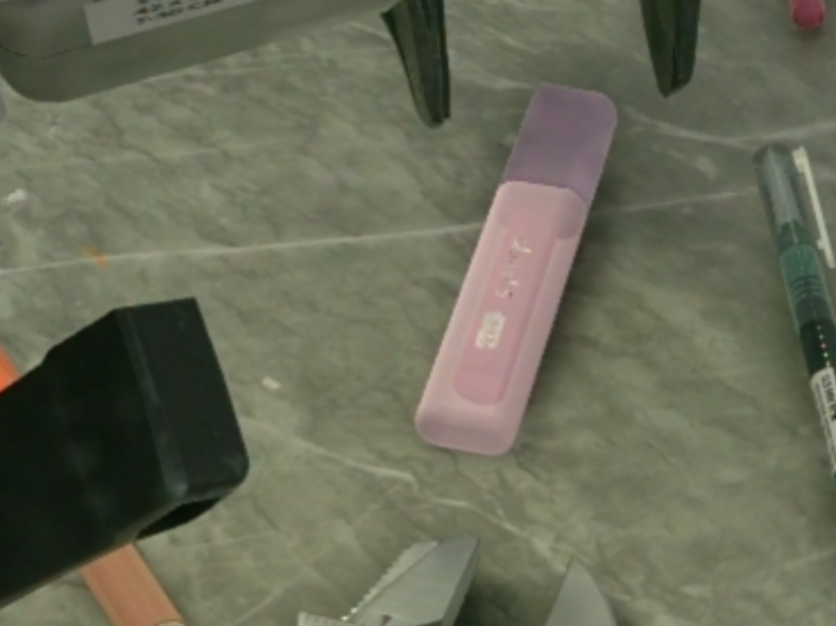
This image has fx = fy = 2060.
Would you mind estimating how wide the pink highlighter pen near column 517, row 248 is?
About 2.4 cm.

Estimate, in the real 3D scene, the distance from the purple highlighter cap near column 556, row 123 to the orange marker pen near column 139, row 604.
About 17.5 cm.

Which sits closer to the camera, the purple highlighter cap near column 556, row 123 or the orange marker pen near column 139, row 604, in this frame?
The orange marker pen.

